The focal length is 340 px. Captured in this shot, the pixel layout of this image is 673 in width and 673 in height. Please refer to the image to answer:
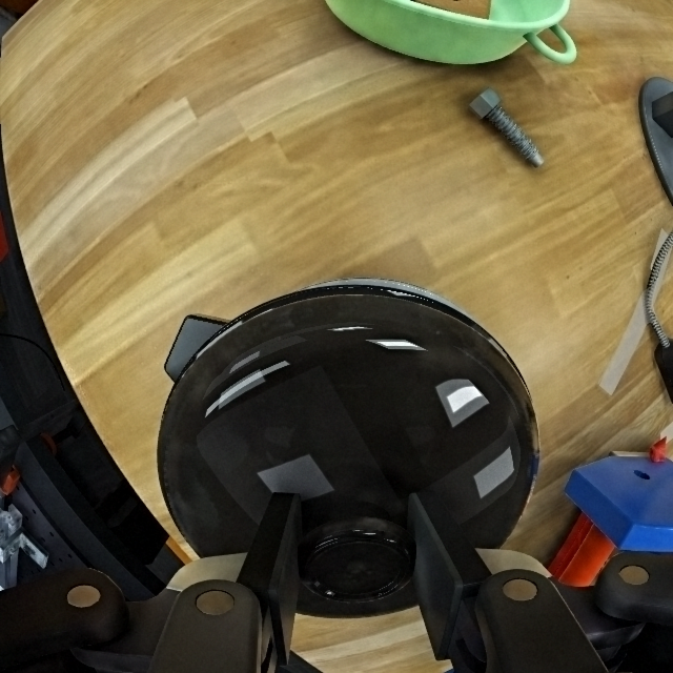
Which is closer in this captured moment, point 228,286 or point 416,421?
point 416,421

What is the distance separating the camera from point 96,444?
1.008 metres

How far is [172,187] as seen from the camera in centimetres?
16.0

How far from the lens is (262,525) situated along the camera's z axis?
0.193 feet

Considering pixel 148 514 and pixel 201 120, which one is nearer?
pixel 201 120

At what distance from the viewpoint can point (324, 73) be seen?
14.9cm

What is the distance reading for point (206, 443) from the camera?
77mm

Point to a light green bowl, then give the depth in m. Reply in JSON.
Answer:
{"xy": [436, 36], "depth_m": 0.113}

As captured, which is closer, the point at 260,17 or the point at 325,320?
the point at 325,320

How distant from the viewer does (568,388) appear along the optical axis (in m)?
0.174

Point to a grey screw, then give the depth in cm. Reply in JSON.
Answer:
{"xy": [490, 107], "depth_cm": 13.6}

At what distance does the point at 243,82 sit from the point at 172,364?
6.30 inches

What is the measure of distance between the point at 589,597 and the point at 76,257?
26.1cm

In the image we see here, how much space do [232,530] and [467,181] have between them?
0.610 ft

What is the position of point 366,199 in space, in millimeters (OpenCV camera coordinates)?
(15, -69, 160)

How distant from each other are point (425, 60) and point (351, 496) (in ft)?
0.717

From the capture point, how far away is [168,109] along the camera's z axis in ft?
0.499

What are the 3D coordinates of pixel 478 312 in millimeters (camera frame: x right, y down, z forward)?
(76, -13, 168)

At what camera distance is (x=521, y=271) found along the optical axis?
16.4 cm
